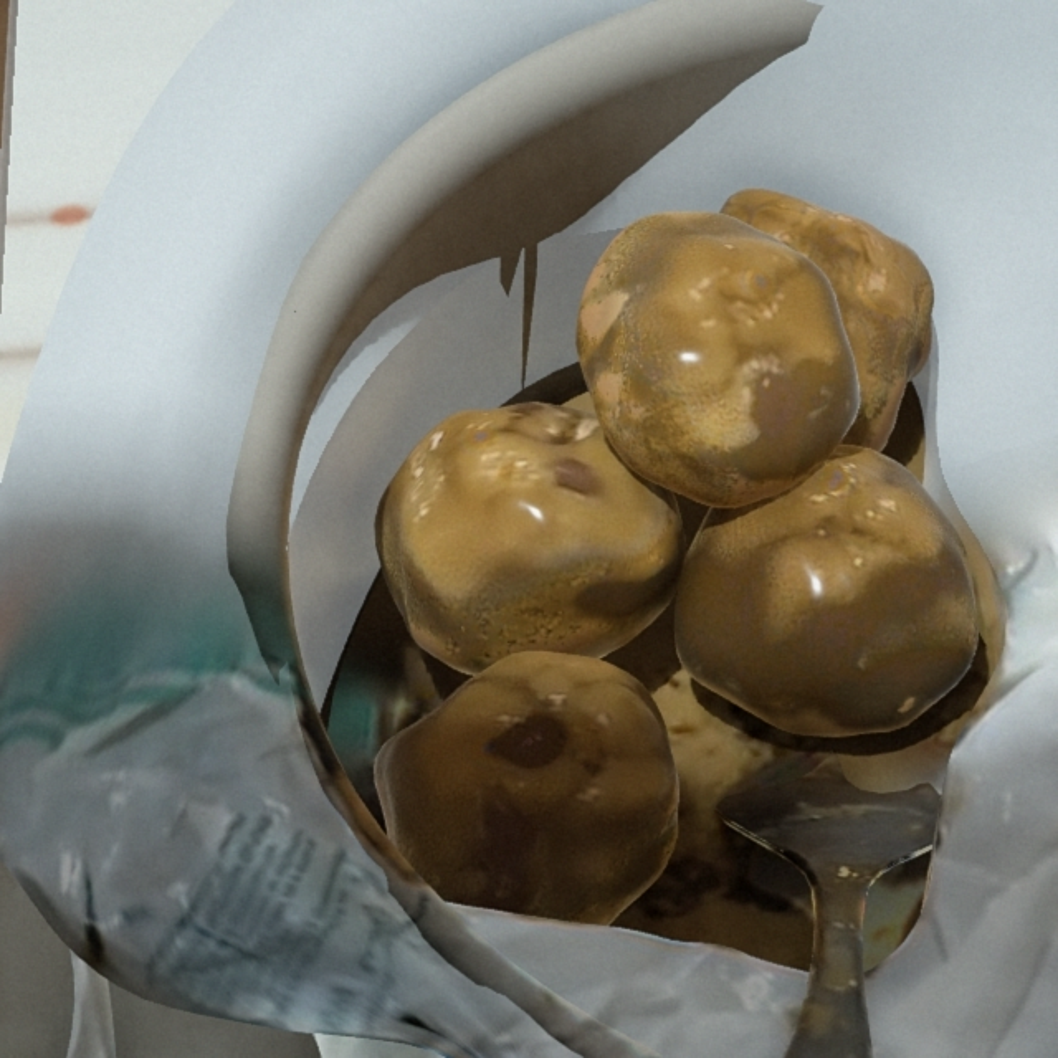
Query: Let me check the distance from the metal utensil at (829, 843) to the dough ball at (683, 336). Answer in centimetres. Answer in a sentence.
Result: The real-world distance between the metal utensil at (829, 843) and the dough ball at (683, 336) is approximately 7.7 centimeters.
Query: Find the true width of the dough ball at (683, 336). Answer in centimetres. Answer in a sentence.
Result: To grasp the dough ball at (683, 336), the gripper must open about 4.0 centimeters.
